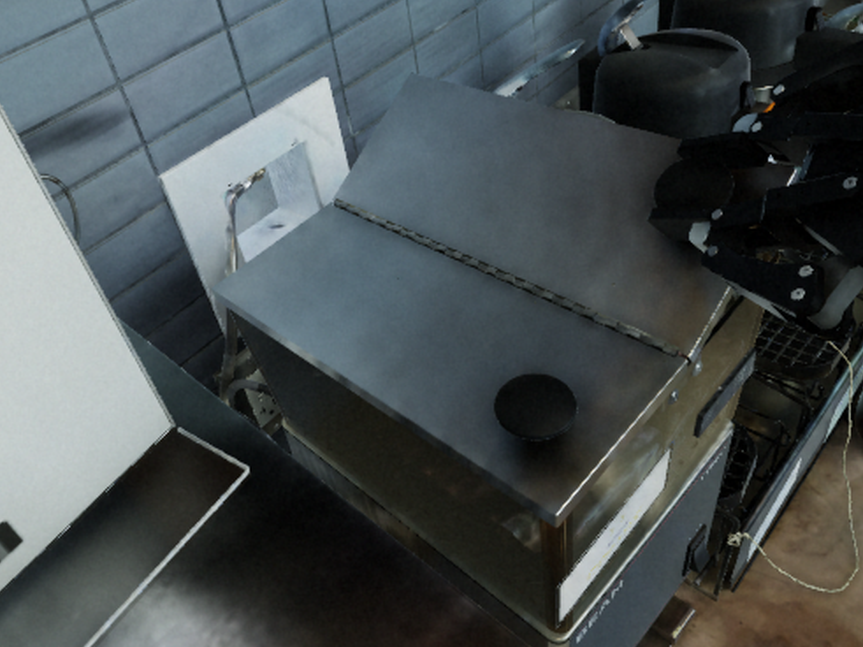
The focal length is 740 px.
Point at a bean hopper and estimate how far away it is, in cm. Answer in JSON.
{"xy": [396, 357], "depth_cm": 40.3}
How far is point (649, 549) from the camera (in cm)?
46.6
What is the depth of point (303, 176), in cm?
68.6
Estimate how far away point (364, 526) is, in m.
0.262
